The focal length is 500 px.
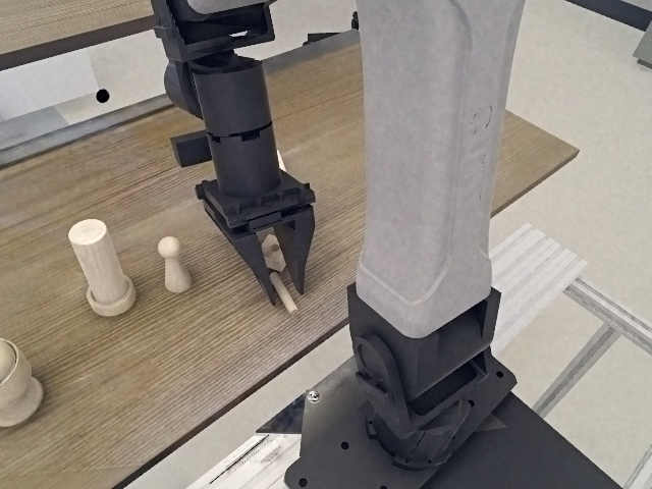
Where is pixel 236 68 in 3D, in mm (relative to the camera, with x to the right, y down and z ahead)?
(-70, -138, 389)

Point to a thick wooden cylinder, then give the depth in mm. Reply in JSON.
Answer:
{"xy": [112, 279], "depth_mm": 426}

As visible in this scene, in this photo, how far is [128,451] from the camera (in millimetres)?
372

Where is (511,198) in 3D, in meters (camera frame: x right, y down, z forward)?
(0.224, -0.056, 0.598)

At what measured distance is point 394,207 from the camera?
243 millimetres

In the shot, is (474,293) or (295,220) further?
(295,220)

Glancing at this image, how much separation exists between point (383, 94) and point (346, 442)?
262 millimetres

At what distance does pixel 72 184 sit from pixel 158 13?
277mm

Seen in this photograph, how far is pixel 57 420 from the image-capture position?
38.5 cm

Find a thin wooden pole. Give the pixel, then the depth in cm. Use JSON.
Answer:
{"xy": [275, 279], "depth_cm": 48.0}

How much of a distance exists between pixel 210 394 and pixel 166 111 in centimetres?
42.3

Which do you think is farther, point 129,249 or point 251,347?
point 129,249

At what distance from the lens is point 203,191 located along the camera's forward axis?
0.467 m

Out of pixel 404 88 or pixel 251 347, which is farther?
pixel 251 347

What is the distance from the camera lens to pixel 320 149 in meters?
0.639

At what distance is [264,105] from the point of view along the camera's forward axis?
1.328 feet

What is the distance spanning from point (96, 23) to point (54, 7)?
0.067 m

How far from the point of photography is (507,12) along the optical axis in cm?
18.7

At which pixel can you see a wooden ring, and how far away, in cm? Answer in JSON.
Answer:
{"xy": [115, 308], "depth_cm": 44.3}

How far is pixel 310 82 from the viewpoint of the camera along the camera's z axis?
0.750m
